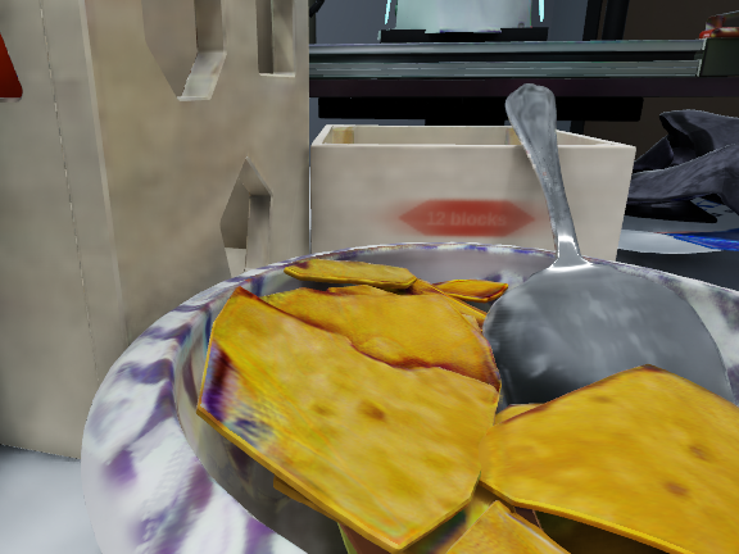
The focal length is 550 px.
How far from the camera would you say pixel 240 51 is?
155 mm

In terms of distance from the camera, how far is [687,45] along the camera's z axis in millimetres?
551

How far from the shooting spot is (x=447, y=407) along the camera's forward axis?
10.2 centimetres

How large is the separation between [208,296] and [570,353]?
84 mm

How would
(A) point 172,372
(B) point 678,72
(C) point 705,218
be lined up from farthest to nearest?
(B) point 678,72 > (C) point 705,218 > (A) point 172,372

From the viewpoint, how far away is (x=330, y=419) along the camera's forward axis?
86mm

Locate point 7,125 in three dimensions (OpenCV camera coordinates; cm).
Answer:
(-6.9, -2.9, 9.9)

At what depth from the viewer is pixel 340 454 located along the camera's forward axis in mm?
79

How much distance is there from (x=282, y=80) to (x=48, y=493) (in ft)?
0.475

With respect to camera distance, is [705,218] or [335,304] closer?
[335,304]

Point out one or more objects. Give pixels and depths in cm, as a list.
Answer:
- yellow snack (398, 275): 15.5 cm

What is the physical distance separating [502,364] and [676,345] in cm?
3.6

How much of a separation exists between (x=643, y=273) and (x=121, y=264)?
0.129m

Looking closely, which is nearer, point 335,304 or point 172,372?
point 172,372

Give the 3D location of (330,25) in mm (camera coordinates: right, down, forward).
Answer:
(-137, -869, 1892)

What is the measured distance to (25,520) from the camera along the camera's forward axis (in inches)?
4.20

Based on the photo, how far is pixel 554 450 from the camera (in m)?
0.086

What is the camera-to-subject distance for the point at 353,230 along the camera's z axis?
23.6cm
